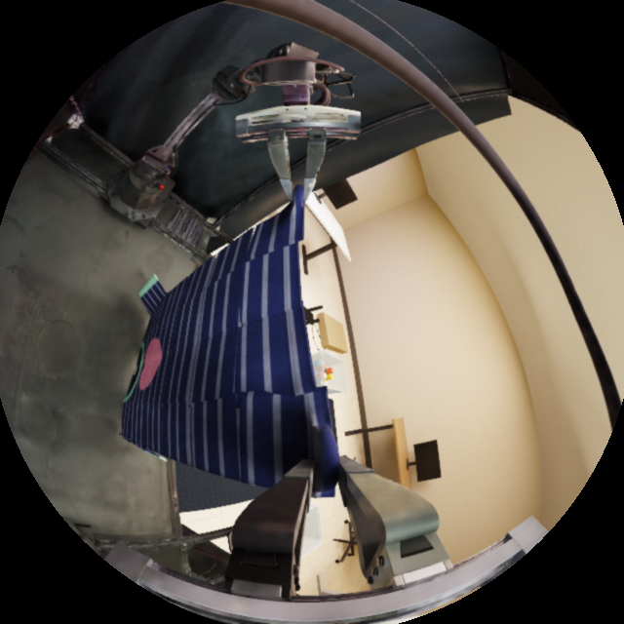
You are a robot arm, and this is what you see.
As seen in the photo, which lies farther from the camera: the spot at (257, 136) or the spot at (231, 176)? I think the spot at (231, 176).
The spot at (368, 97) from the spot at (257, 336), distance, in cm? Roughly 70.3 cm in a straight line.
For the spot at (189, 144) and the spot at (368, 97), how much farther from the camera is the first, in cm? I'd say 10.4 cm.
The spot at (197, 528) or the spot at (226, 390), which one's closer? The nearer one is the spot at (226, 390).
Say whether the spot at (257, 336) is located less than 10 cm from the camera that shot this. no
How far off is the spot at (231, 176) from the spot at (197, 528), in cm? Just about 181.1 cm.
how far apart the spot at (226, 390) and the spot at (257, 136)
Give it in cm. It's about 30.0 cm.
